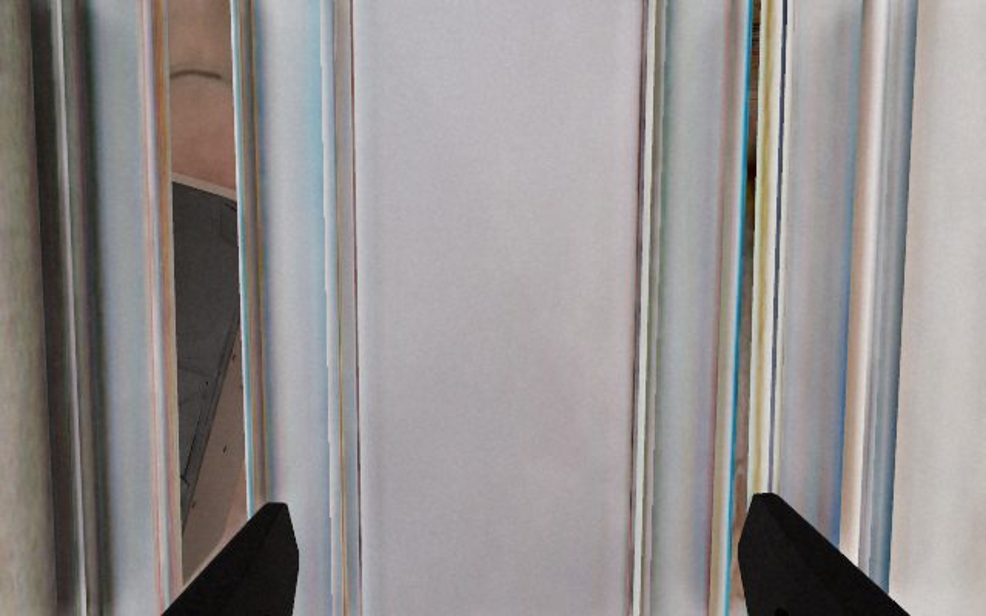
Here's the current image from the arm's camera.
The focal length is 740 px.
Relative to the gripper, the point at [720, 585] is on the right.
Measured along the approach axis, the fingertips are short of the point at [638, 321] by 35 mm.
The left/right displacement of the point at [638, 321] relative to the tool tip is 22 mm right.
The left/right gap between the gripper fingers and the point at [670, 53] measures 27 mm right.
